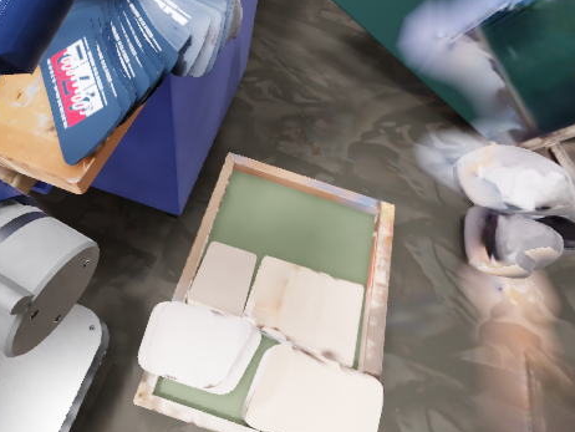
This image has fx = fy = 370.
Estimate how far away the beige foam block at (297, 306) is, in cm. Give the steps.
True span ≈ 20.1 cm
Opposite edges: (251, 291), (358, 326)
Span in the image = √((358 − 251)² + (326 − 291)²) = 113 px
Distance from the camera = focal length × true span / span in the image = 370 × 20.1 / 113 = 65.8 cm
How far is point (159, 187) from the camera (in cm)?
116.8
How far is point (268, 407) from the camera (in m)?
0.550
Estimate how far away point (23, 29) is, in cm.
17.8
